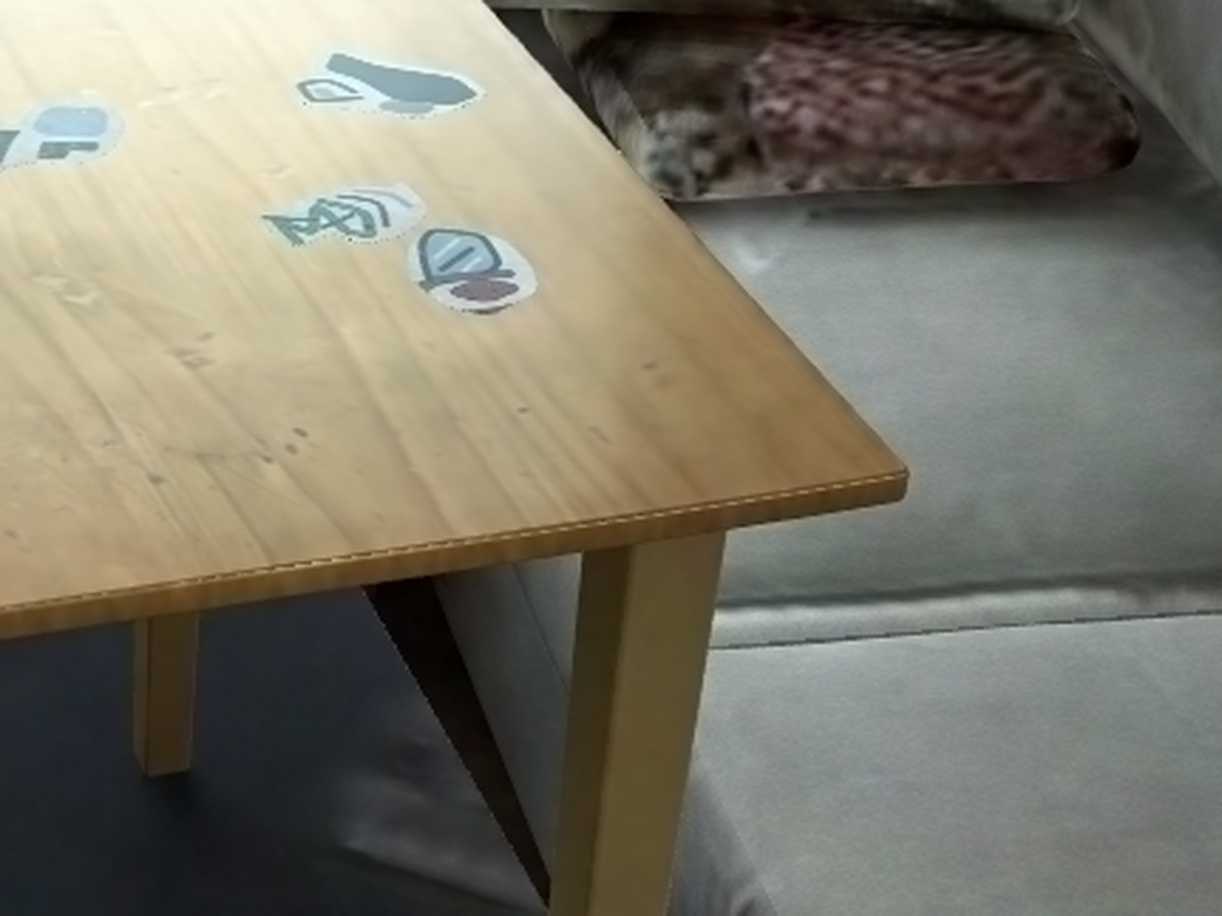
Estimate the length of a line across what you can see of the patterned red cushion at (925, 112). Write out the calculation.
Actual size ≈ 38.0 cm
Opposite edges: (592, 103), (1139, 119)
Size in the image = sqrt((1139 - 592)^2 + (119 - 103)^2) = 547 px
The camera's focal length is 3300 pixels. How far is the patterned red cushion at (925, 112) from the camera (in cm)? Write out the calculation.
Depth = focal length * actual size / size in the image = 3300 * 38.0 / 547 = 229.3 cm
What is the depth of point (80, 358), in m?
1.051
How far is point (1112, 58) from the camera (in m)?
2.516
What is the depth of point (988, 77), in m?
2.300
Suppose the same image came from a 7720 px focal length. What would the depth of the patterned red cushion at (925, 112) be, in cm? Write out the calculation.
Depth = focal length * actual size / size in the image = 7720 * 38.0 / 547 = 536.3 cm
